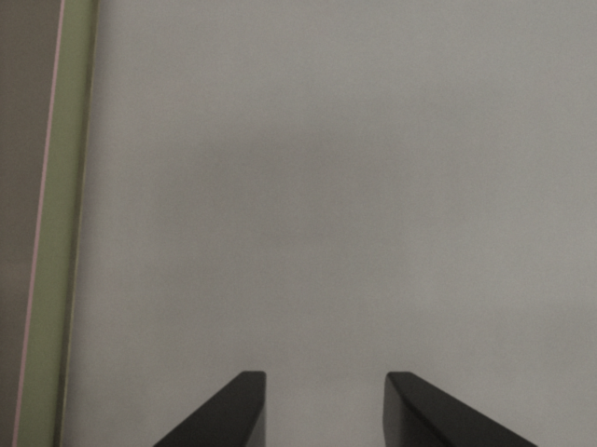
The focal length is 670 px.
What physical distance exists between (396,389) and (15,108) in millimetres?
94

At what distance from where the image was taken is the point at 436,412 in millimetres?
89

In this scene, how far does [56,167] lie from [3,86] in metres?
0.02

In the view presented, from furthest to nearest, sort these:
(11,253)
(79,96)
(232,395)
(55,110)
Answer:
(79,96), (55,110), (11,253), (232,395)

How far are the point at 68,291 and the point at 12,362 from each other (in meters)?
0.04

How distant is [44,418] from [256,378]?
0.06 meters

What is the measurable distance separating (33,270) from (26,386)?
2.2 cm

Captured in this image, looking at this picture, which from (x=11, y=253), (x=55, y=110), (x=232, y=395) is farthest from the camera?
(x=55, y=110)

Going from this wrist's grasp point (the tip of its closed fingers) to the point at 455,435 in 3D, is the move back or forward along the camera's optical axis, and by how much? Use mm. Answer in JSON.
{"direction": "back", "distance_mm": 30}

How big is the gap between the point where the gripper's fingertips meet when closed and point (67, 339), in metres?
0.07

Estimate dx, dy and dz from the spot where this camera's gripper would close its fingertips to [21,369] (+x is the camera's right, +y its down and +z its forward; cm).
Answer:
(-5.4, -0.4, 0.8)

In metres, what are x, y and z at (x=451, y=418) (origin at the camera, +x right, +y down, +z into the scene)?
(0.020, 0.025, 0.086)

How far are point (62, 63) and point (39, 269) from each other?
5.0cm

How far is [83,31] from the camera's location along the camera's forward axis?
0.18 m

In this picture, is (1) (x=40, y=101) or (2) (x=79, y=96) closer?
(1) (x=40, y=101)

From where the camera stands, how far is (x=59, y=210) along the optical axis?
151 mm

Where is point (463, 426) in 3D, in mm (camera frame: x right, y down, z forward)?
(21, 26, 84)

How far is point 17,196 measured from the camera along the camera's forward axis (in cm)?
12.9

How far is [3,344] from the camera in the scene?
0.12m

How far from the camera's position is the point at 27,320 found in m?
0.12

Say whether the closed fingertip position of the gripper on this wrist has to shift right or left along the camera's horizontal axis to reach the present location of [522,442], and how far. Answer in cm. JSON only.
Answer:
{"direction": "right", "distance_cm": 2.2}

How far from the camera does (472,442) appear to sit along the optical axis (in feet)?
0.26

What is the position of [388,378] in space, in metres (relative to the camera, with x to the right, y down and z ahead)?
(0.014, 0.025, 0.106)

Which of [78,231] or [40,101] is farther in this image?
[78,231]

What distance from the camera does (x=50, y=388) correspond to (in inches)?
5.70

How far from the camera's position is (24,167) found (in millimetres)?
132

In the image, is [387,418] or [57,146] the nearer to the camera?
[387,418]
